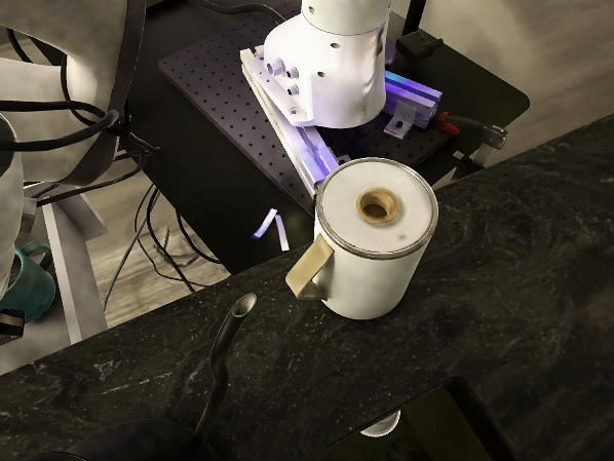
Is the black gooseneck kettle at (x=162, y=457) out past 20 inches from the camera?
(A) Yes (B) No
(B)
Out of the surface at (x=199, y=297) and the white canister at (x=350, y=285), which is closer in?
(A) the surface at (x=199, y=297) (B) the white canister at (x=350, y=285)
(B)
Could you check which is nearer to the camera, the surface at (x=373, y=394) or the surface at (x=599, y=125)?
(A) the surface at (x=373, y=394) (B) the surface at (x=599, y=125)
(A)
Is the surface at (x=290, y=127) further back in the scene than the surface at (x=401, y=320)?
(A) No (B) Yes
(B)
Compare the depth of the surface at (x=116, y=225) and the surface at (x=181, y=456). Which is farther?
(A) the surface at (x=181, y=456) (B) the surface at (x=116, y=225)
(B)
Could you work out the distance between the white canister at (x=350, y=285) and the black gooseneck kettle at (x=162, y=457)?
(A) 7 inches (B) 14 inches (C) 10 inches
(A)
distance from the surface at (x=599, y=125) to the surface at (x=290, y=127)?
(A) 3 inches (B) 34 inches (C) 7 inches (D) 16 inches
(D)
